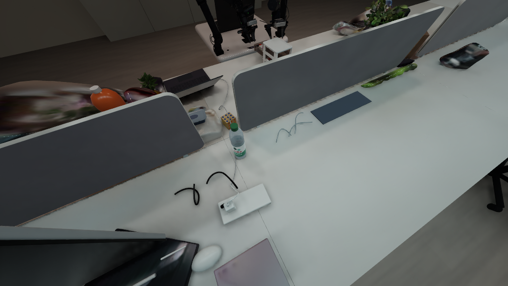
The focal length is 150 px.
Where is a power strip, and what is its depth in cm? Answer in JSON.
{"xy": [252, 198], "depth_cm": 59.0}
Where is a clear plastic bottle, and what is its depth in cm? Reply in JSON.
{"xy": [235, 140], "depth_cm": 57.5}
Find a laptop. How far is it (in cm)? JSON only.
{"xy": [186, 82], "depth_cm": 103.5}
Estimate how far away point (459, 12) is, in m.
0.90
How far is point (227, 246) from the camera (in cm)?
53.3
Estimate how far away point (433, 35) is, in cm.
97.3
